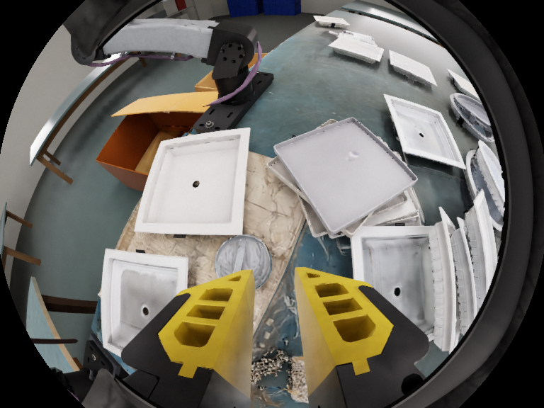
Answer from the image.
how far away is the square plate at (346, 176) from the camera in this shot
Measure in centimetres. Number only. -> 18.6
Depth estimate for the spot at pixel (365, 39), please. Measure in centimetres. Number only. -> 44.1
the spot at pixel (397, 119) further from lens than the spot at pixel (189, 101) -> No.
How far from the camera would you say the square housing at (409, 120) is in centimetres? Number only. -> 27.2
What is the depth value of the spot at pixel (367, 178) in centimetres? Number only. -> 18.1
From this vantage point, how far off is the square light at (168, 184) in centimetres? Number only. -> 24.3
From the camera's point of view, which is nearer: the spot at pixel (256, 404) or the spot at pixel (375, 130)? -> spot at pixel (256, 404)
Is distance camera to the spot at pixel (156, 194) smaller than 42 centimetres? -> Yes.
